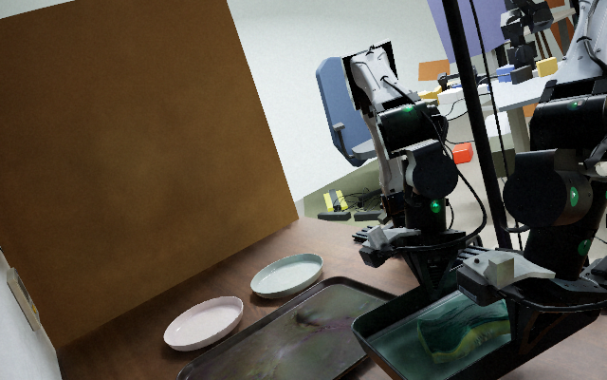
Operator: please estimate depth for the spot at (158, 281)
A. 1.4 meters
B. 0.7 meters
Robot: A. 1.4 meters
Operator: ok so the white plate near (200, 325) and the spot at (247, 258), which one is further away from the camera in this shot
A. the spot at (247, 258)
B. the white plate near (200, 325)
Robot: A. the spot at (247, 258)
Operator: Can you tell me which is farther away, the spot at (127, 308) or the spot at (12, 76)?
A. the spot at (127, 308)
B. the spot at (12, 76)
Robot: A. the spot at (127, 308)
Operator: Which is nearer to us in this shot, the spot at (278, 173) or the spot at (63, 99)?
A. the spot at (278, 173)
B. the spot at (63, 99)
Robot: B. the spot at (63, 99)
Operator: The white plate near (200, 325) from the spot at (199, 217), distance?
A. 1.0 meters
B. 0.2 meters
C. 0.4 meters
D. 0.6 meters
Robot: C. 0.4 meters
Operator: Please report the distance between the lens and the spot at (199, 217).
A. 0.4 meters
B. 2.7 meters
C. 1.4 meters
D. 0.8 meters
Robot: C. 1.4 meters
Operator: what is distance between the spot at (12, 76) and the spot at (63, 99)
No need to be exact.
Robot: 0.1 meters
